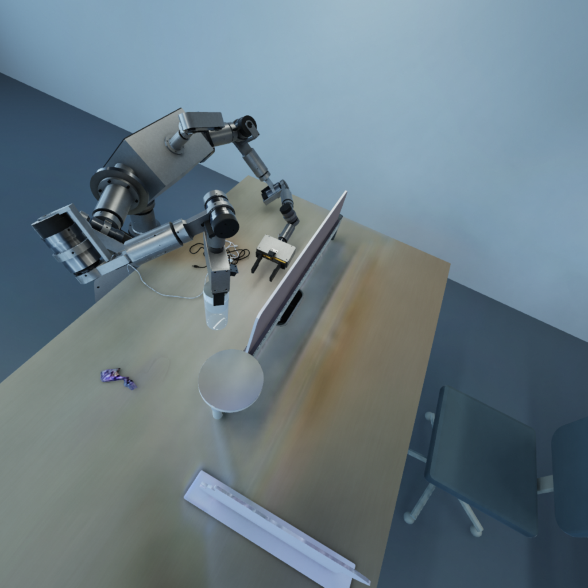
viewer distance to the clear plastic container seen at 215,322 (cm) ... 97.6
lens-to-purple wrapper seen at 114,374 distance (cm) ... 103.3
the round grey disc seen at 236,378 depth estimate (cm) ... 95.0
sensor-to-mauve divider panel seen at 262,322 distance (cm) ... 99.3
